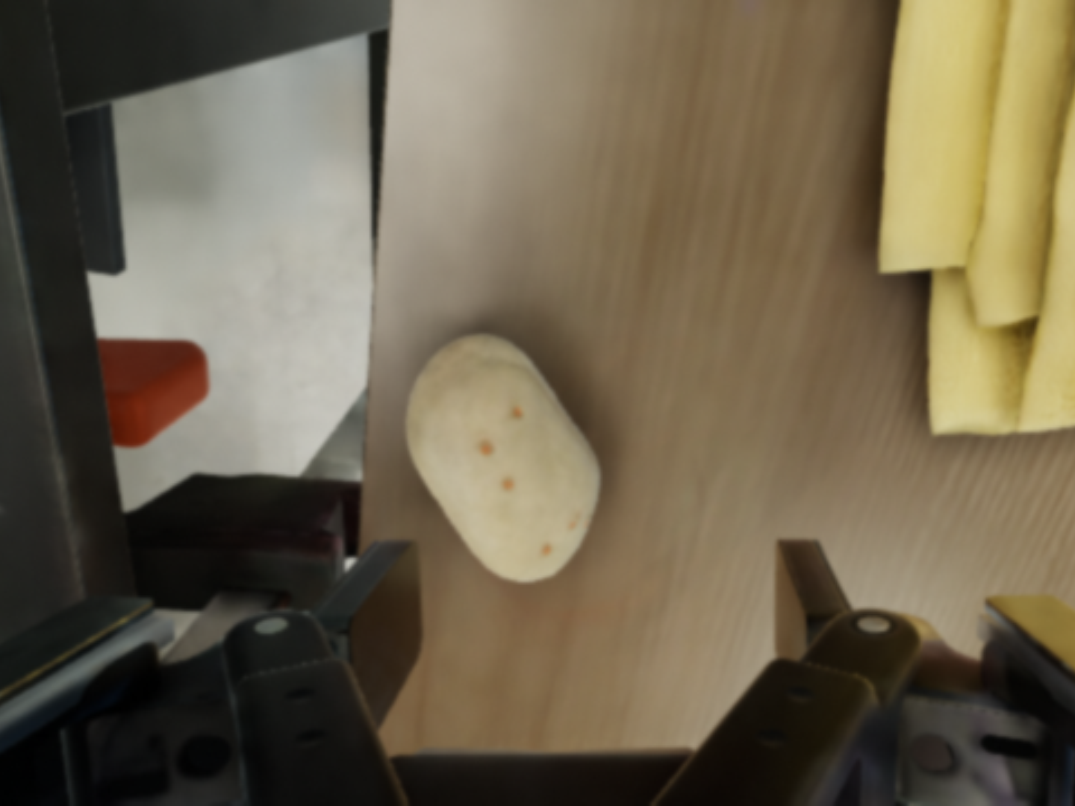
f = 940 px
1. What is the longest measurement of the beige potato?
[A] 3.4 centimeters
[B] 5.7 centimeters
[B] 5.7 centimeters
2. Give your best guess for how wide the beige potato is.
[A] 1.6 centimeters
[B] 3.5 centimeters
[B] 3.5 centimeters
